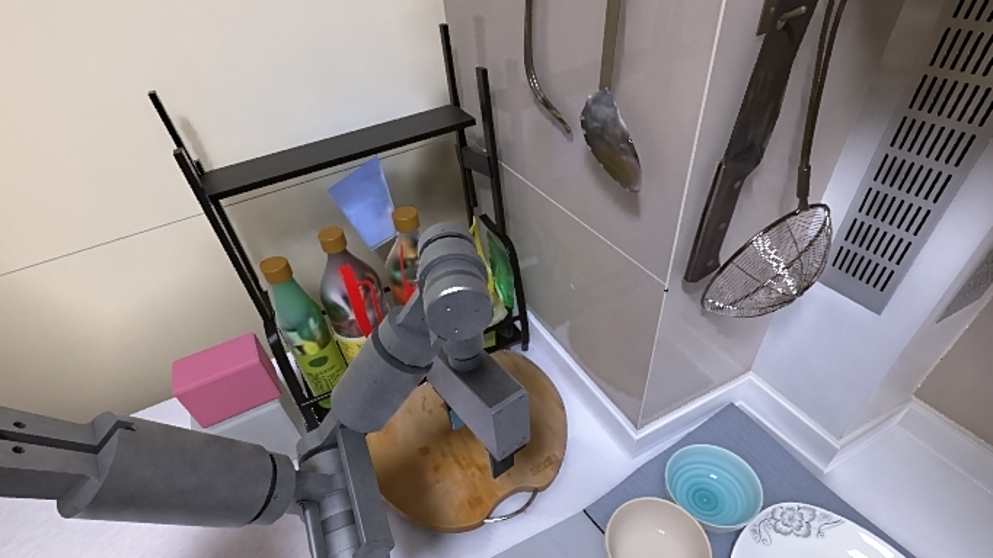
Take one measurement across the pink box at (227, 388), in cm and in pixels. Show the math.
Physical size ≈ 10.4 cm
Opposite edges: (211, 348), (238, 414)
Apparent size = √((238 - 211)² + (414 - 348)²) = 71 px
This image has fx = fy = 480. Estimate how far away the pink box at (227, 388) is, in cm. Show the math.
Depth = focal length · physical size / apparent size = 480 · 10.4 / 71 = 70.3 cm
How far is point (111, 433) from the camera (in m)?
0.310
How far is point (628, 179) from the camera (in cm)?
46.7
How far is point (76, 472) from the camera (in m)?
0.282
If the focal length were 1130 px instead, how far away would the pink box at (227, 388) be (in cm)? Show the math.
Depth = focal length · physical size / apparent size = 1130 · 10.4 / 71 = 165.5 cm
